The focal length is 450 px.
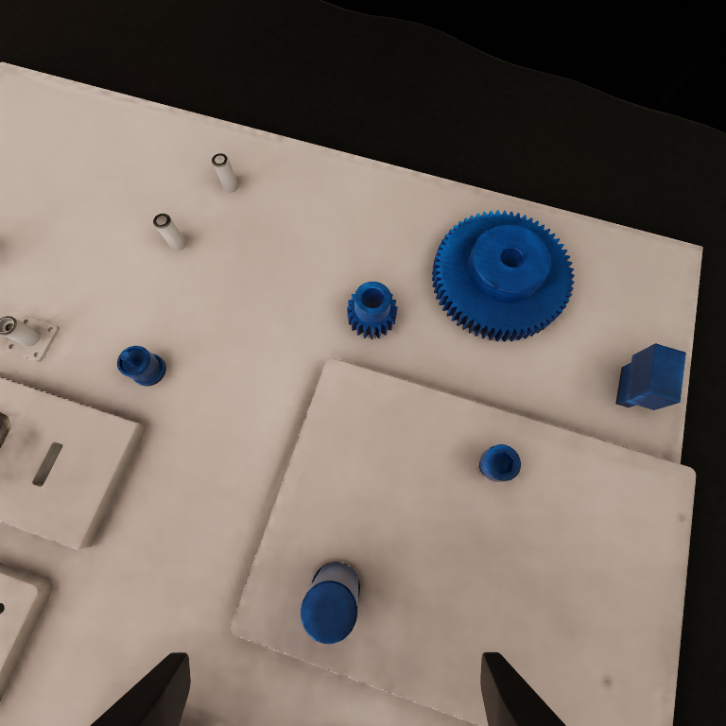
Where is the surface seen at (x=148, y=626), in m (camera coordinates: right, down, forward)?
(-0.080, 0.098, 0.167)

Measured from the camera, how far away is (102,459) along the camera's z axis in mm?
176

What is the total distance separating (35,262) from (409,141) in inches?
7.76

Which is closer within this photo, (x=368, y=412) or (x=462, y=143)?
(x=368, y=412)

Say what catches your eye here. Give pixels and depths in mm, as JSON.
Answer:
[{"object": "small blue gear", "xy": [363, 313], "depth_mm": 183}, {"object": "blue round disc", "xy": [534, 281], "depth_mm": 187}, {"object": "small blue cylinder", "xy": [495, 470], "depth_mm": 156}, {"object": "blue short cylinder", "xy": [325, 602], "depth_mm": 125}, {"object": "blue block", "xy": [650, 382], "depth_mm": 169}]

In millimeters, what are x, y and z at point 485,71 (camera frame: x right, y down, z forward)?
(70, -166, 254)

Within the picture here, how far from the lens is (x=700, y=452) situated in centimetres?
19.3

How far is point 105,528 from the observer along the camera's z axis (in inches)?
6.95

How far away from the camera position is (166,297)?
0.206m

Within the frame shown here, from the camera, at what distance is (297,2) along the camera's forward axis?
26.6 cm

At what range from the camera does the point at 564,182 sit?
0.234 m

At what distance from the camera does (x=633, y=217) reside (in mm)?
228

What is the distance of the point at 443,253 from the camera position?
0.663 feet

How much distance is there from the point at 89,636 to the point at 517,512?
6.53 inches

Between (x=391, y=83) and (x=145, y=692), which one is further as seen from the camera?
(x=391, y=83)

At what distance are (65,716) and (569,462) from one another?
20.5cm

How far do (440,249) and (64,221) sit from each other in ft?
0.600

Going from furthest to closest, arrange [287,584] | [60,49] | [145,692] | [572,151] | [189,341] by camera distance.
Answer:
[60,49] > [572,151] > [189,341] > [287,584] > [145,692]
